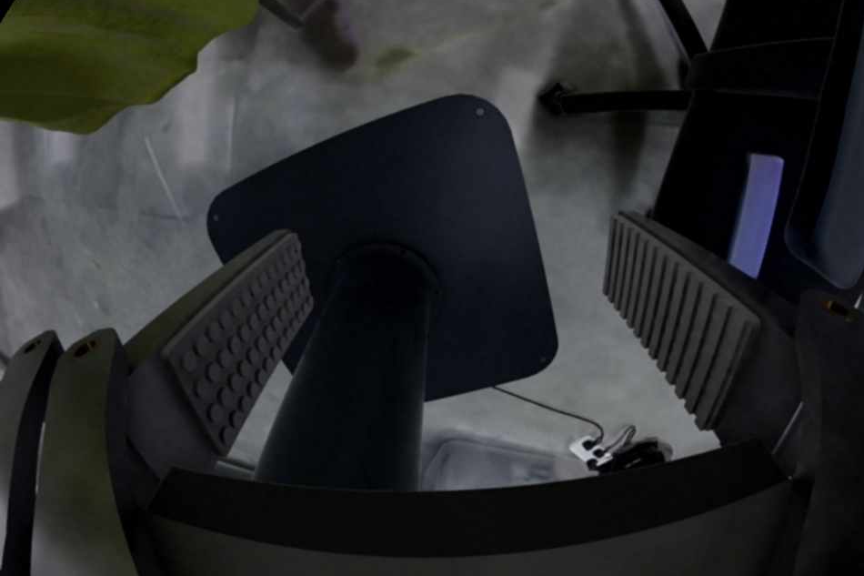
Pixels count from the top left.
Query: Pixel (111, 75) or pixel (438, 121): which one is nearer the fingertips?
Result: Pixel (111, 75)
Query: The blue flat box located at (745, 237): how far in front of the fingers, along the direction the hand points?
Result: 21.3 cm
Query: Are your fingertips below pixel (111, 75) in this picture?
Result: Yes
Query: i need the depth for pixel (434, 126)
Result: 47.8 cm
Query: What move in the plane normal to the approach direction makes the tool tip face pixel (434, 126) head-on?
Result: Left 2.6 cm; up 2.7 cm
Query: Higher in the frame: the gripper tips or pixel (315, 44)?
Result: Pixel (315, 44)
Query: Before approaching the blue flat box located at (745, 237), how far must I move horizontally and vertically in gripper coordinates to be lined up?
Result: Right 31.7 cm; down 5.5 cm
